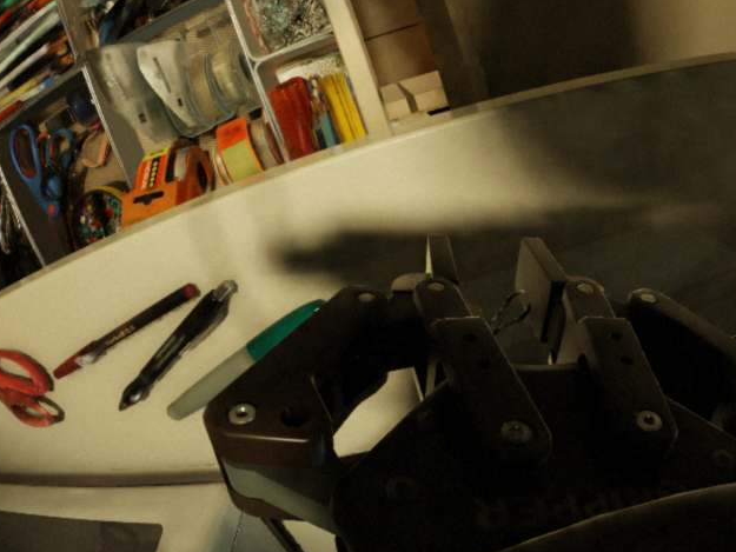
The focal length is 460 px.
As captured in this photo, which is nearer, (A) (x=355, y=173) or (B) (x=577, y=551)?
(B) (x=577, y=551)

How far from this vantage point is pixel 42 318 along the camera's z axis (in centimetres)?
26.6

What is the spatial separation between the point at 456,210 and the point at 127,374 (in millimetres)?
239

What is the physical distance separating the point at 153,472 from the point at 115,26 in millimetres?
388

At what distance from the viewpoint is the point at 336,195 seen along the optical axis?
226 mm

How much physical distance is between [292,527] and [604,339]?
34.9 centimetres

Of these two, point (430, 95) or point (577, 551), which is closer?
point (577, 551)

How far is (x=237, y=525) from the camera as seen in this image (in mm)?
273

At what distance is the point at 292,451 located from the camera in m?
0.074

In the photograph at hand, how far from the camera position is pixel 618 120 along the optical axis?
202mm

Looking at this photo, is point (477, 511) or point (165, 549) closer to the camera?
point (477, 511)

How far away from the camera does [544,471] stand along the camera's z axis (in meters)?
0.068

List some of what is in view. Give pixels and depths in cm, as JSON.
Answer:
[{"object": "pen", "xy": [172, 300], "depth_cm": 24.3}, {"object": "blue scissors", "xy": [55, 210], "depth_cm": 41.5}]

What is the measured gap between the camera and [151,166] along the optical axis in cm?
35.7

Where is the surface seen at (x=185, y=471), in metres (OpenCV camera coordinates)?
(-0.142, 0.150, 0.314)

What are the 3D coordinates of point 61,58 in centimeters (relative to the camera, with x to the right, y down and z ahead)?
(-30.4, -21.5, 35.0)

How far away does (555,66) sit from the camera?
0.383 meters

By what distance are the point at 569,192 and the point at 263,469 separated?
20.4cm
